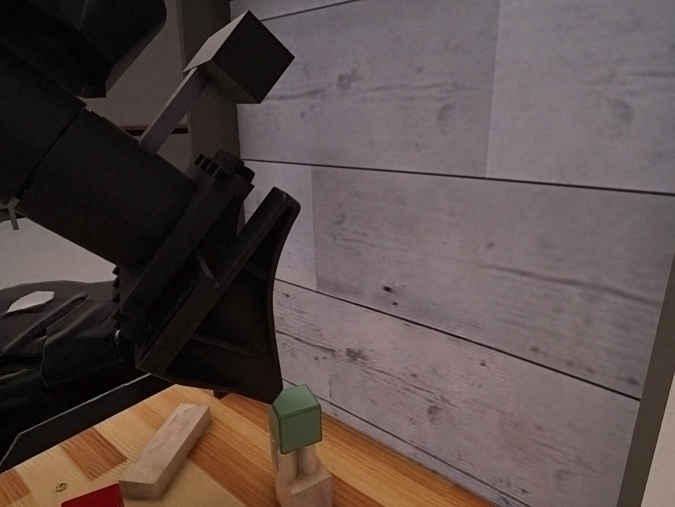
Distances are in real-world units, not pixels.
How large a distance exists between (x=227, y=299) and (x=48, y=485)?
257 mm

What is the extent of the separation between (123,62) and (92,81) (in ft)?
0.06

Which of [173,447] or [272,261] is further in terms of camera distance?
[173,447]

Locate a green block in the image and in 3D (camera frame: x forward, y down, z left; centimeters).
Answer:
[297, 402], at (28.9, 9.9, 2.7)

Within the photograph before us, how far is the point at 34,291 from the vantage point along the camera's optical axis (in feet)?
2.47

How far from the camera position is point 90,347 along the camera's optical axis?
503 millimetres

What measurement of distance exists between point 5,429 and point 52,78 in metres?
0.42

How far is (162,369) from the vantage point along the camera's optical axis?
7.55 inches

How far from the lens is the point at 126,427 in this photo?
1.295 ft

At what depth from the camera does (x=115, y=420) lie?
404mm

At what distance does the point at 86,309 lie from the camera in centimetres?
61.2

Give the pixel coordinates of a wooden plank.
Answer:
[188, 419]

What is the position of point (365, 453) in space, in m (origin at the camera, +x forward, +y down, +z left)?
(0.356, 0.164, -0.023)

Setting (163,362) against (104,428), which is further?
(104,428)

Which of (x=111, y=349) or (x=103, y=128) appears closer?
(x=103, y=128)

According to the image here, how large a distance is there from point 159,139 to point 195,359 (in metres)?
0.11

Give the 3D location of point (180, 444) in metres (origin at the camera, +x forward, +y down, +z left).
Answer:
(0.352, 0.153, 0.127)

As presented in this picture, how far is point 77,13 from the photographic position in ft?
0.60

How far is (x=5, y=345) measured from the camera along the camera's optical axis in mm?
519
